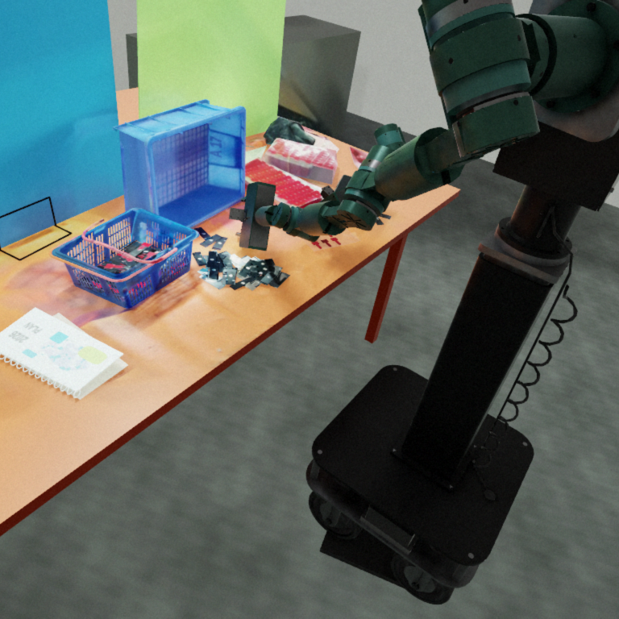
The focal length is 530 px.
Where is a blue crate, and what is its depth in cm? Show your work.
Position in the image: (201, 139)
Edges: (177, 108), (195, 224)
Size in the image = sqrt((195 - 177)^2 + (224 - 108)^2) = 117 px
Physical size ≈ 29.2 cm
Depth = focal length * physical size / size in the image = 530 * 29.2 / 117 = 132.3 cm
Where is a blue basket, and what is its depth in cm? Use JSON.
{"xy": [71, 264], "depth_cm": 101.9}
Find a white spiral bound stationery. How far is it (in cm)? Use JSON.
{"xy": [56, 344], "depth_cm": 94.7}
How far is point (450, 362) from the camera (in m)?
1.125
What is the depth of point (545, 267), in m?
0.930
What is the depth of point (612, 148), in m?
0.703
